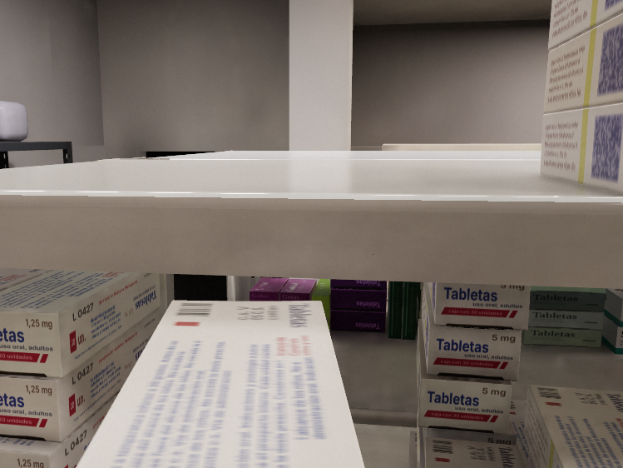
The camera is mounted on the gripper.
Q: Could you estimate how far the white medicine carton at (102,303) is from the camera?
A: 0.271m
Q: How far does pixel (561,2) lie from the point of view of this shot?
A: 0.264m
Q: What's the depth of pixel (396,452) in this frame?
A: 0.455m
